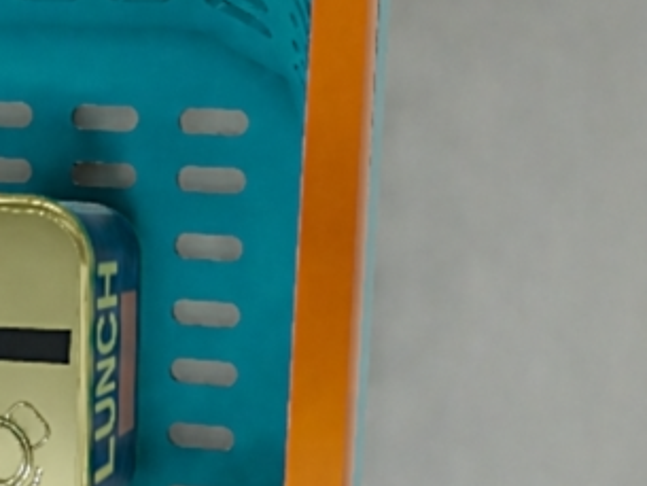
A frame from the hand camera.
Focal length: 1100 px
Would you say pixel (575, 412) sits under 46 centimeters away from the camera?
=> yes
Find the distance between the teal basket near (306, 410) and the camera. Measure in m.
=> 0.154 meters
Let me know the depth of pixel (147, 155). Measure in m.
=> 0.331 meters
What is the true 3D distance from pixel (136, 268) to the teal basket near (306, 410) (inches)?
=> 7.0 inches
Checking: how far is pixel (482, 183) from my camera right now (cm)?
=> 31.6 centimeters
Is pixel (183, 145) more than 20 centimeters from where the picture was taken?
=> yes
